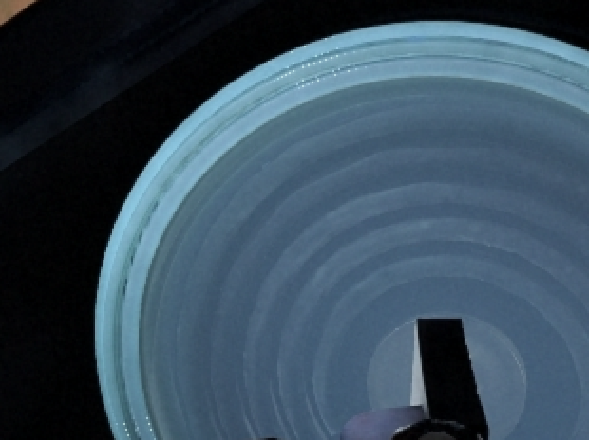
What is the depth separation between the spot at (447,325) and the spot at (57,152), the farther of the two? Give it in millimetres. Number only.

194

Could you tell me how far apart the spot at (569,103) and the spot at (447,325) really are? Give it in millimetres. Number only.

142

What depth does the camera see the spot at (21,54) at? Give it in millimetres. Number only.

337

Camera distance of the spot at (569,103)? Give it in millimetres. Number only.

285

How far would I have to move to get from the spot at (57,152) to the spot at (95,247) in a straight line? Give it in millimetres. Number only.

34

I'd like to know how much farther the spot at (95,247) is than the spot at (316,80) from where the camera is. Give it in millimetres. Number only.

61

In this picture, how far from the camera is the spot at (436,344)? Give it in millimetres. Number only.

156

What distance separates the spot at (436,344) from the spot at (316,80)? Give it in millimetres. Number only.

158

